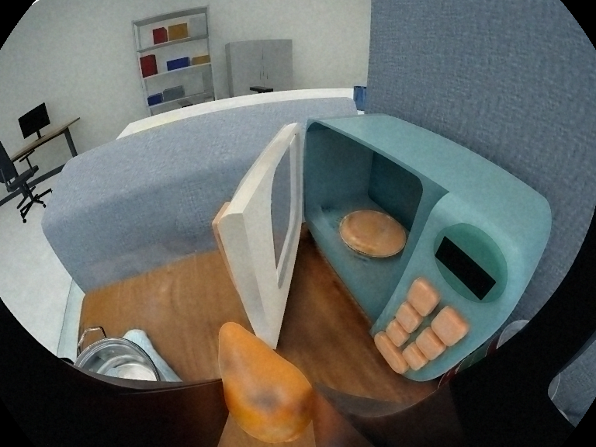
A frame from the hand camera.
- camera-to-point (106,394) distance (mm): 23
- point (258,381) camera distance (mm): 68
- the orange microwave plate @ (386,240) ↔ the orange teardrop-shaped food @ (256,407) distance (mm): 203
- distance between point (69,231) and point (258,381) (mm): 386
